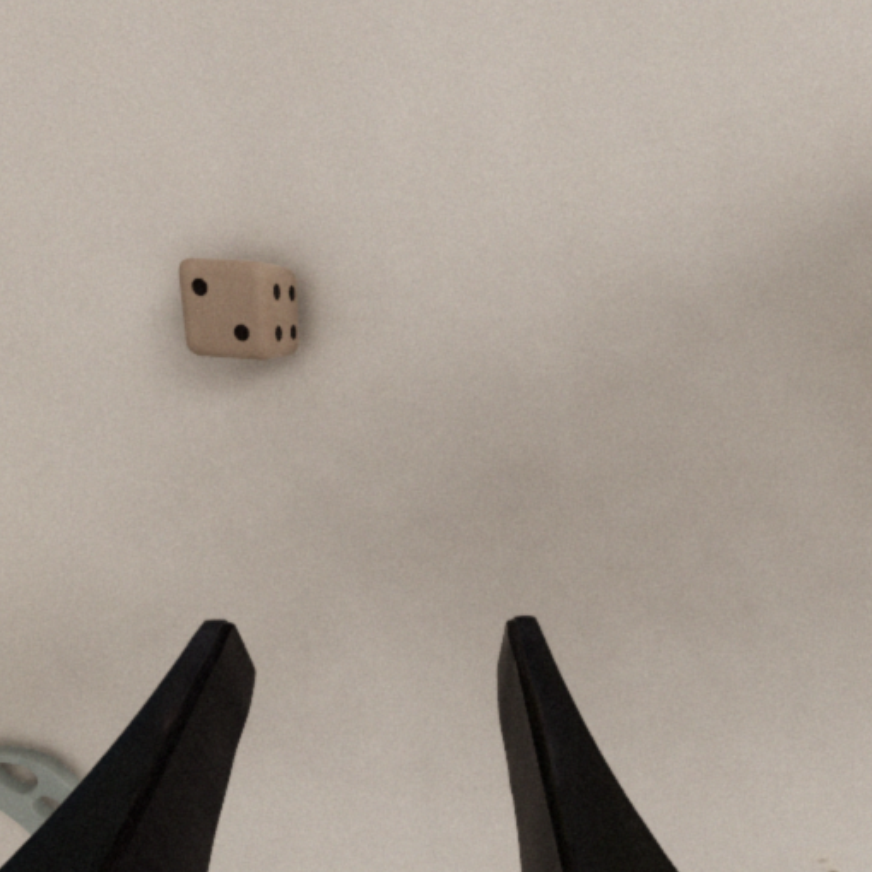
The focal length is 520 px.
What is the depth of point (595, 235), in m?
0.169
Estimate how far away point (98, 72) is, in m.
0.171
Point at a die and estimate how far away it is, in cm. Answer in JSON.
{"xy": [267, 310], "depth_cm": 16.3}
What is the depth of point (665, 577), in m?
0.206
